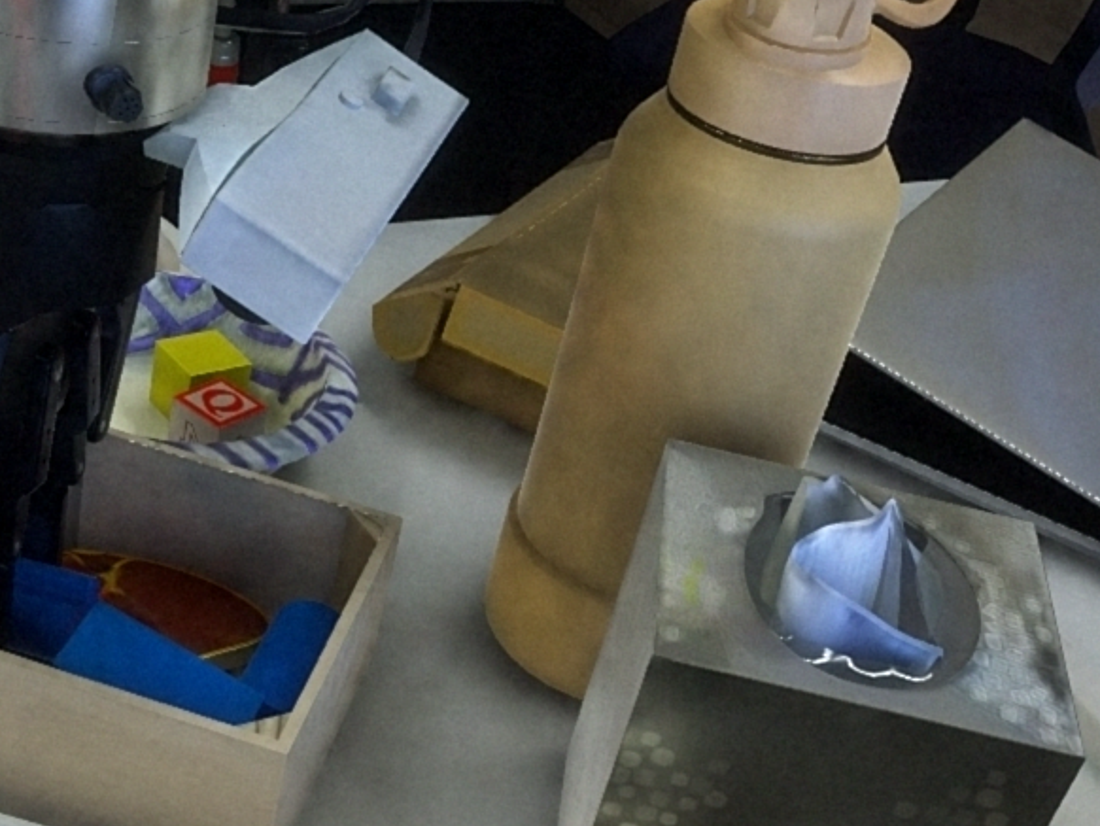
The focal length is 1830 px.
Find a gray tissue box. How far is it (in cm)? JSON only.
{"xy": [798, 632], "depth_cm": 47.9}
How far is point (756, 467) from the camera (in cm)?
54.2
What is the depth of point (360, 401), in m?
0.79
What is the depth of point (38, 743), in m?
0.54
